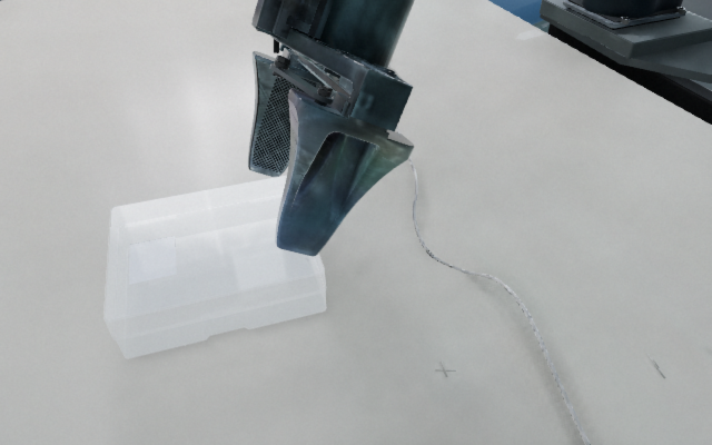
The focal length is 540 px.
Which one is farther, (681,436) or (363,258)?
(363,258)

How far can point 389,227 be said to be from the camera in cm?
35.4

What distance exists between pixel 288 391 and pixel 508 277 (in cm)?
14.3

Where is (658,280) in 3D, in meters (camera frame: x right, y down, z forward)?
(0.175, 0.034, 0.315)

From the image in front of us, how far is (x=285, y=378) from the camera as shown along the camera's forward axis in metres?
0.269

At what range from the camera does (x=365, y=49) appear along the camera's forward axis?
25.2cm

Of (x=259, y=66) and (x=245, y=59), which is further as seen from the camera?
(x=245, y=59)

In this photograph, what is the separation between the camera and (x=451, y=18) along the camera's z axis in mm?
634

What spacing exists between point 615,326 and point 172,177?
0.308m

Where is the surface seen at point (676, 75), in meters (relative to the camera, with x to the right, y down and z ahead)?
(0.297, -0.136, 0.501)

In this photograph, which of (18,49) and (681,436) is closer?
(681,436)

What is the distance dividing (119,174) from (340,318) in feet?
0.716

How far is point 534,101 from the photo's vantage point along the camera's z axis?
1.570 feet

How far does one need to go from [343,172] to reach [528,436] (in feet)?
0.476

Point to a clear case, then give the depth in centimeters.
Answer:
[233, 269], 27.8 centimeters

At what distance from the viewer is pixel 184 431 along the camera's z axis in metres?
0.248

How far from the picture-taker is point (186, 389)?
265 millimetres

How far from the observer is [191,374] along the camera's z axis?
271 millimetres
